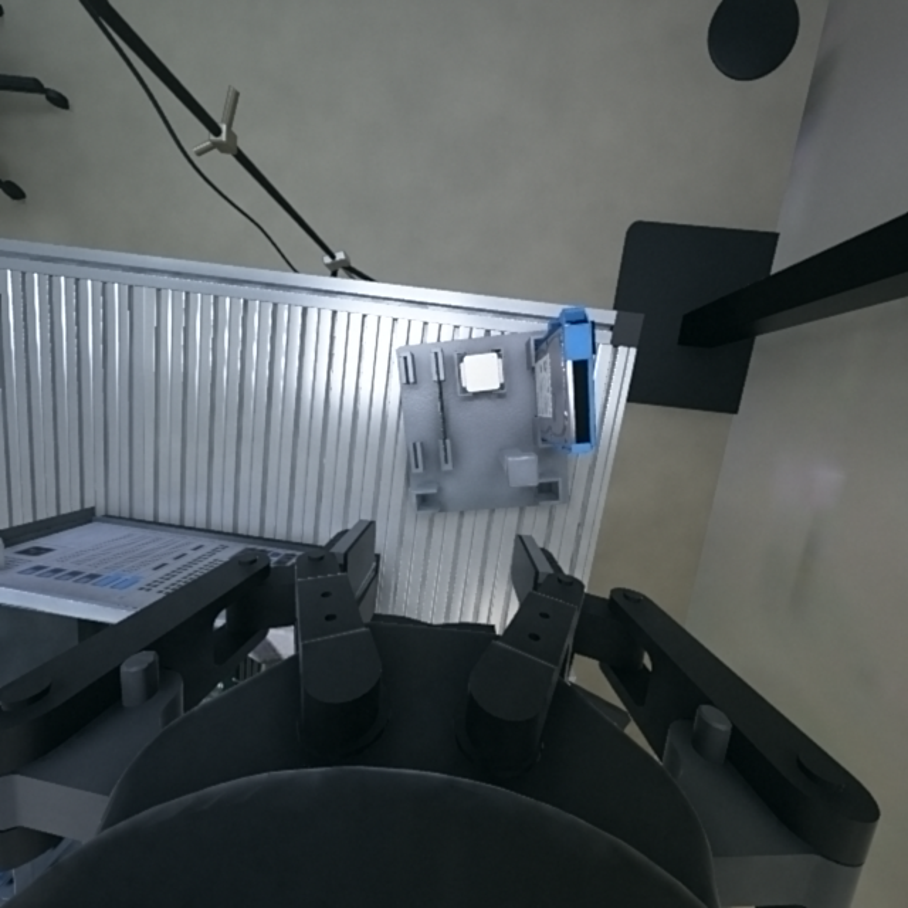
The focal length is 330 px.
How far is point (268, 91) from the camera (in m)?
1.143
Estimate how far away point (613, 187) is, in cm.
111.5
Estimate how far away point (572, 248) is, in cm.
114.8
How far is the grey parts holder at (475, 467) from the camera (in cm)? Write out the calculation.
Real size ≈ 22.3 cm
Edges: (474, 337), (492, 509)
Size in pixels = sqrt((492 - 474)^2 + (509 - 337)^2) = 173 px
Depth = focal length * real size / size in pixels = 330 * 22.3 / 173 = 42.5 cm
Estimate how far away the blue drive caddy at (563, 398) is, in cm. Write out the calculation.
Real size ≈ 11.8 cm
Edges: (563, 308), (563, 449)
Size in pixels = 449 - 308 = 141 px
Depth = focal length * real size / size in pixels = 330 * 11.8 / 141 = 27.6 cm
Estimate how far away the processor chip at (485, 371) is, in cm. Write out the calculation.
Real size ≈ 5.1 cm
Edges: (461, 374), (503, 370)
Size in pixels = sqrt((503 - 461)^2 + (374 - 370)^2) = 42 px
Depth = focal length * real size / size in pixels = 330 * 5.1 / 42 = 40.1 cm
